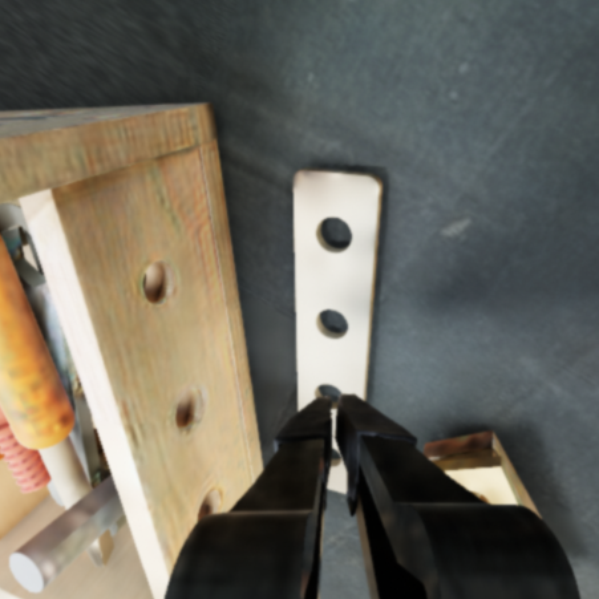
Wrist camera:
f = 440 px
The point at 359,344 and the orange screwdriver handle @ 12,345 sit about 4.7in from each other.
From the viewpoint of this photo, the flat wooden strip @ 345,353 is 6.9in away.
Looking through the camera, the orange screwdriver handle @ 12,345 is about 5.8in away.
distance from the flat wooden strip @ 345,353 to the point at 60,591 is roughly 6.6in
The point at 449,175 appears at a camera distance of 5.4in.
